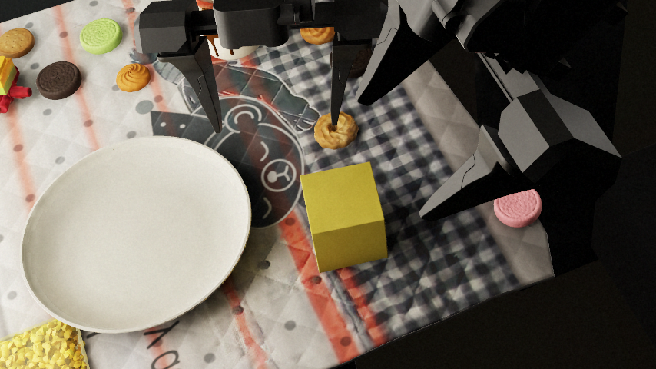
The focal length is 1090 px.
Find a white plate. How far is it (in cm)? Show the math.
Pixel: (159, 199)
Edge pixels: (27, 288), (243, 180)
Span in the image = √((243 - 27)² + (288 - 180)²) = 241 px
Physical span ≈ 19.6 cm
Distance from the camera = focal length · physical span / span in the image = 1090 · 19.6 / 241 = 88.6 cm
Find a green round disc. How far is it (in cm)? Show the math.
Pixel: (106, 31)
Edge pixels: (82, 45), (119, 26)
Span in the image = √((119 - 82)² + (45 - 26)²) = 42 px
Physical span ≈ 4.1 cm
Distance from the camera = focal length · physical span / span in the image = 1090 · 4.1 / 42 = 106.4 cm
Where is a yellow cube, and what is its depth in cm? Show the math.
Pixel: (333, 226)
Edge pixels: (336, 168), (355, 264)
Span in the image = √((355 - 336)² + (264 - 168)²) = 98 px
Physical span ≈ 8.1 cm
Distance from the camera = focal length · physical span / span in the image = 1090 · 8.1 / 98 = 90.1 cm
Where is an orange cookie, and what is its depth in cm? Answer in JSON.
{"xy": [139, 74], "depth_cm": 103.9}
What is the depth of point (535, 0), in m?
0.524
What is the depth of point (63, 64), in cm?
105.7
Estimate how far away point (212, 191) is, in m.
0.947
